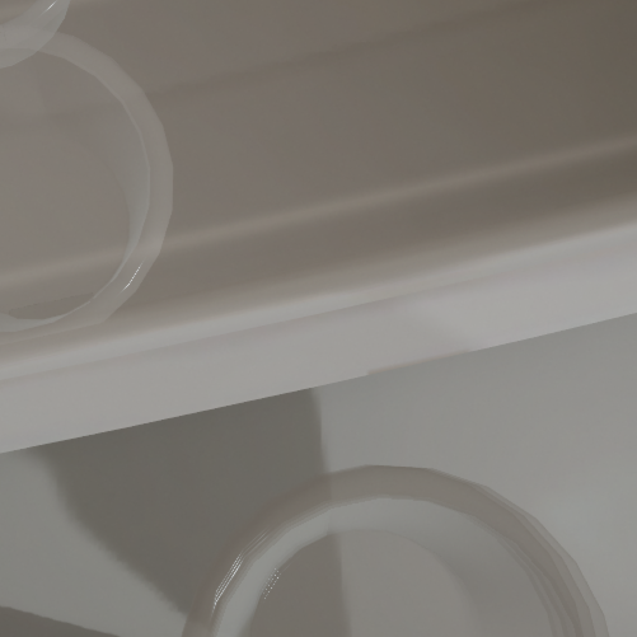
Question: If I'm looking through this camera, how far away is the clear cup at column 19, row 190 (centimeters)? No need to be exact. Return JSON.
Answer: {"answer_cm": 18}

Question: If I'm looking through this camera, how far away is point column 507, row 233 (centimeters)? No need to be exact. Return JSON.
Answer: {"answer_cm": 16}

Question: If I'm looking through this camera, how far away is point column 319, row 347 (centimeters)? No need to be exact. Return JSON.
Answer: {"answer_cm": 12}

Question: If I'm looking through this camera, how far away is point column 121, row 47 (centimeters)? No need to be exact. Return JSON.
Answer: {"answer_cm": 18}

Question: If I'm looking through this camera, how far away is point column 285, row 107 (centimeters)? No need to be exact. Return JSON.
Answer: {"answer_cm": 18}

